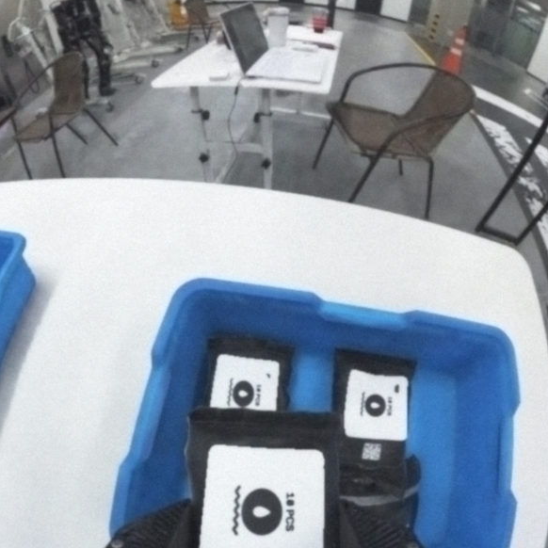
Input: depth from camera for the chair at (x=422, y=136)
(Unit: centimeters) Answer in JSON.
Output: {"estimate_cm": 120.4}
Input: how far past the surface at (x=230, y=543) is the side table at (x=7, y=116), depth-wise
(Unit: centimeters) Answer in JSON.
Output: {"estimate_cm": 73.4}
Input: If I'm looking through this camera, how far away is the black packet at (x=243, y=475)? (Unit: centimeters) Answer in JSON.
Output: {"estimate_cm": 11.6}
Input: Need to know the nearer one: the white tumbler at (x=279, y=19) or the surface at (x=56, y=352). Answer in JSON.
Output: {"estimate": "surface at (x=56, y=352)"}
Input: is the surface at (x=153, y=441) behind the surface at (x=52, y=207) depth-wise
Answer in JSON.
Output: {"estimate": false}
Input: distance camera the surface at (x=181, y=343)
(Unit: centimeters) Answer in JSON.
Output: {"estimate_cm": 23.5}
Input: Estimate how far from the lens the surface at (x=191, y=358) is. (Unit: centimeters) Answer in JSON.
Output: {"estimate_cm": 24.8}
